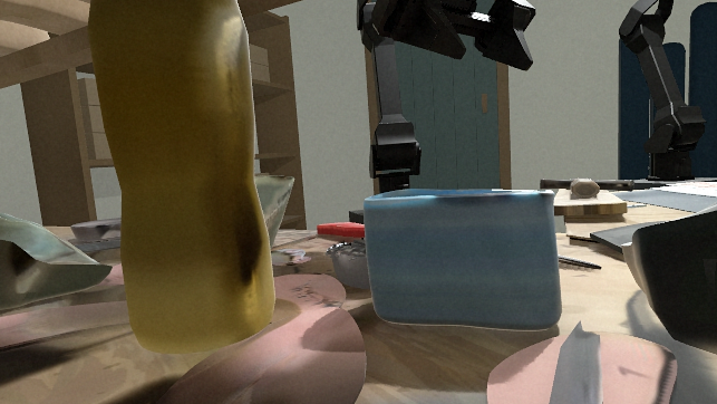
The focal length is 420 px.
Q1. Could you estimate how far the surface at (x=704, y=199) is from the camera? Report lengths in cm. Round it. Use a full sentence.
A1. Seen from the camera, the surface at (x=704, y=199) lies at a depth of 57 cm.

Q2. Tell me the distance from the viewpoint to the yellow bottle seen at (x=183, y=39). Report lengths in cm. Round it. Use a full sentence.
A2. The camera is separated from the yellow bottle seen at (x=183, y=39) by 20 cm.

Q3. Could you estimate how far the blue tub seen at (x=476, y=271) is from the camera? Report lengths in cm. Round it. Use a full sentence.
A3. Seen from the camera, the blue tub seen at (x=476, y=271) lies at a depth of 22 cm.

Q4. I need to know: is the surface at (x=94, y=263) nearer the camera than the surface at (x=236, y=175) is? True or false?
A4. False

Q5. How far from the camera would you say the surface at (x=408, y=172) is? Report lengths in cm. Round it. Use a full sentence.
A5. Along the camera's viewing axis, the surface at (x=408, y=172) is 76 cm out.

